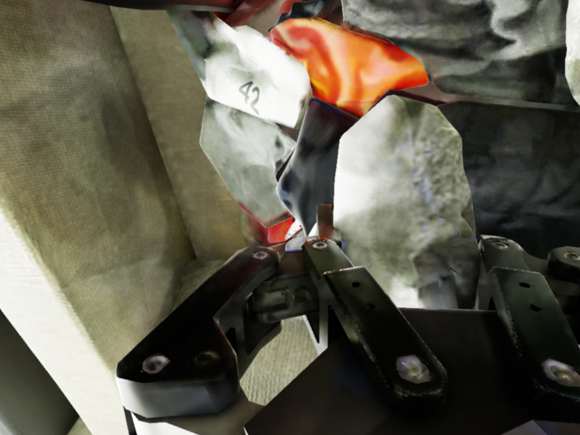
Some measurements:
* **larger camera distance the spot at (579, 345) or the orange cloth at pixel (334, 78):** The orange cloth at pixel (334, 78).
* **camera-to-spot at (274, 268) distance:** 11 cm.
* **viewer distance to the spot at (447, 70):** 33 cm.
* **distance camera to the spot at (174, 396):** 7 cm.
